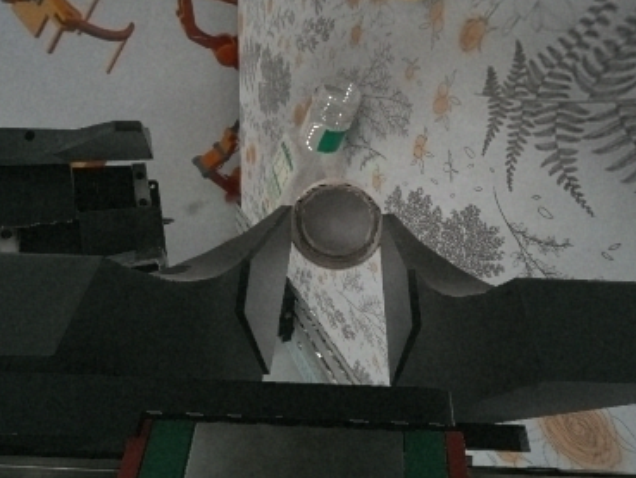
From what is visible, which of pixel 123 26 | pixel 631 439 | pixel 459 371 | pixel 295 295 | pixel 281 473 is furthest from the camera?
pixel 123 26

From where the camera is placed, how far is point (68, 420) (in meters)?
0.03

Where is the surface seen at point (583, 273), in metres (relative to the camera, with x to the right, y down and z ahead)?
(0.128, 0.016, 0.156)

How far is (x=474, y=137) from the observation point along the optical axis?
202 mm

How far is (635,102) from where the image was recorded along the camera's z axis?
0.13 metres

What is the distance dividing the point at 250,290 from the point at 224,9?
2.573 feet

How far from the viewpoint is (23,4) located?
597mm

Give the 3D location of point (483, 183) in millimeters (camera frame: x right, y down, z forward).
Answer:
(102, -34, 201)

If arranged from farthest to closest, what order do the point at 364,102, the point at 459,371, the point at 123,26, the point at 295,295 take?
the point at 123,26 > the point at 295,295 > the point at 364,102 > the point at 459,371

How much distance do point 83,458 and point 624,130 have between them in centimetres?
19.1

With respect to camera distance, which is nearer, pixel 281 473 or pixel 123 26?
pixel 281 473

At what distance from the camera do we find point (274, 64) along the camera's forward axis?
0.51 m

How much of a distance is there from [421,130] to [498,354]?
22.9cm

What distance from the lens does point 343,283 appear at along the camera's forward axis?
15.35 inches

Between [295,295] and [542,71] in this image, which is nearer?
[542,71]

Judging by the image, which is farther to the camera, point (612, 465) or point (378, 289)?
point (378, 289)

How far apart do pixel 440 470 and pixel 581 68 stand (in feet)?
0.61

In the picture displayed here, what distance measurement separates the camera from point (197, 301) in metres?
0.07

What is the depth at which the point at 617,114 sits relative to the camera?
134mm

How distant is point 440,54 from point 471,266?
14.1cm

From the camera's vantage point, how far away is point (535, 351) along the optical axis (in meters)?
0.03

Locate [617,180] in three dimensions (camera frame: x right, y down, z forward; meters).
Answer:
(0.130, -0.025, 0.137)
